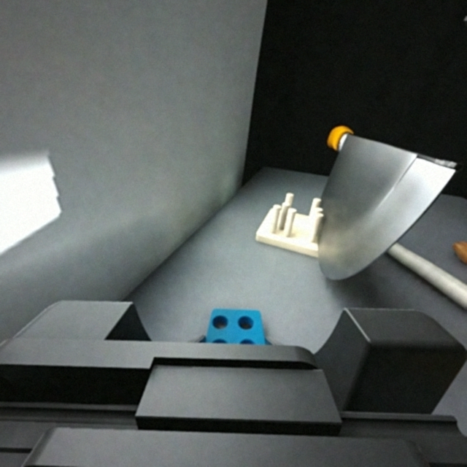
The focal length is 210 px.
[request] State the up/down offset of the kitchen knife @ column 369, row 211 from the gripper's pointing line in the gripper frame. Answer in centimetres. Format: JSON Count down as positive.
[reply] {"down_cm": -8.8}
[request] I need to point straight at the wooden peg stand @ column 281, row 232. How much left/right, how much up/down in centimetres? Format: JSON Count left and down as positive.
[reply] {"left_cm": -6.3, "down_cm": -1.2}
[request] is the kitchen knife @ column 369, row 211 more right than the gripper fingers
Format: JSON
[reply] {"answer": true}
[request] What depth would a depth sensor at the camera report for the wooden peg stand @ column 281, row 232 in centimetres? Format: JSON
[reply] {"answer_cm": 29.8}
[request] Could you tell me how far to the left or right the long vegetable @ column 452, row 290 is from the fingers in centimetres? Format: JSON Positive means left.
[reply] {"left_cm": -21.9}
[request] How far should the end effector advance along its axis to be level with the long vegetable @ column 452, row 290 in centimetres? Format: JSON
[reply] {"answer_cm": 7.1}
